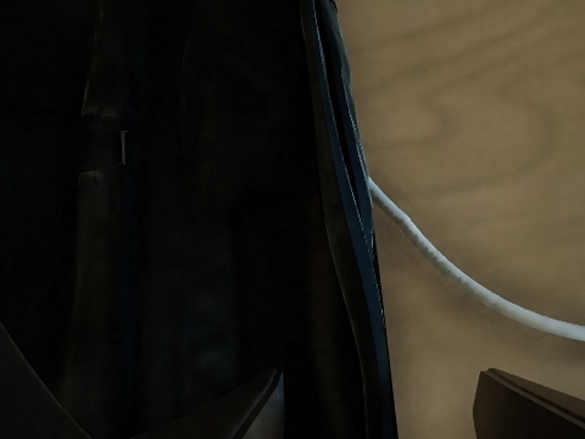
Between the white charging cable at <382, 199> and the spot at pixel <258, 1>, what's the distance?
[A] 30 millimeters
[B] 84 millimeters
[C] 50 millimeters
[C]
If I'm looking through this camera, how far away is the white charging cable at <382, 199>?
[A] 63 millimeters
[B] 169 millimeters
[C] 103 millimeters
[B]
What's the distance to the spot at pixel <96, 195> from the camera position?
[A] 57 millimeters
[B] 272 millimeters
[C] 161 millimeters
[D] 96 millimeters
[C]
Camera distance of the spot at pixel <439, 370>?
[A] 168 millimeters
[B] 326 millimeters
[A]
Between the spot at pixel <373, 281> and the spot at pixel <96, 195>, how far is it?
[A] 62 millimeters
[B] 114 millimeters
[A]
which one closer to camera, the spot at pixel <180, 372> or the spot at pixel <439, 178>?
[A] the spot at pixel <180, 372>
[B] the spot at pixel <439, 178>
[A]
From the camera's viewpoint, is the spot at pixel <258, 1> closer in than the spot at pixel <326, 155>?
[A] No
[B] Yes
[A]
